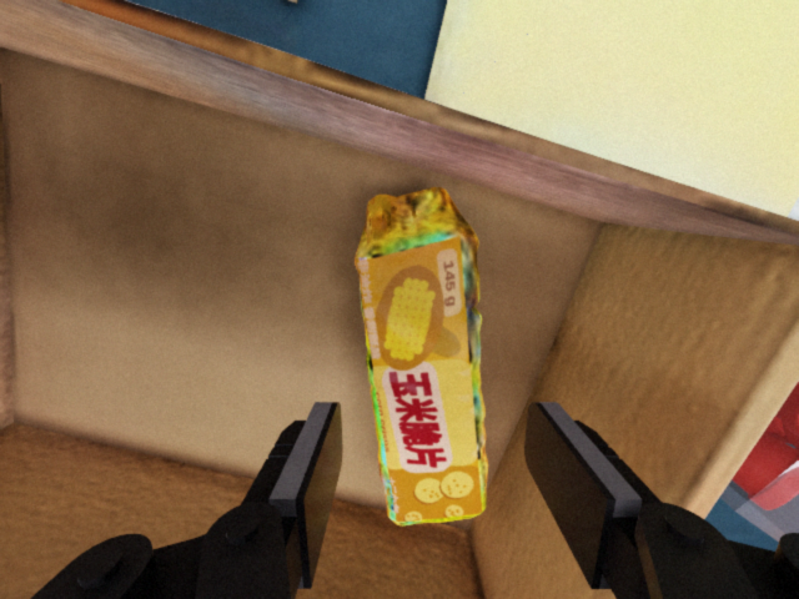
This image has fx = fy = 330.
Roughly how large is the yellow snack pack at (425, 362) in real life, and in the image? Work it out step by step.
True span ≈ 18.5 cm
Opposite edges: (412, 192), (438, 522)
Span in the image = √((438 - 412)² + (522 - 192)²) = 331 px
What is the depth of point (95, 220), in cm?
19.9
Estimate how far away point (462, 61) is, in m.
0.17
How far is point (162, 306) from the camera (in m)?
0.21
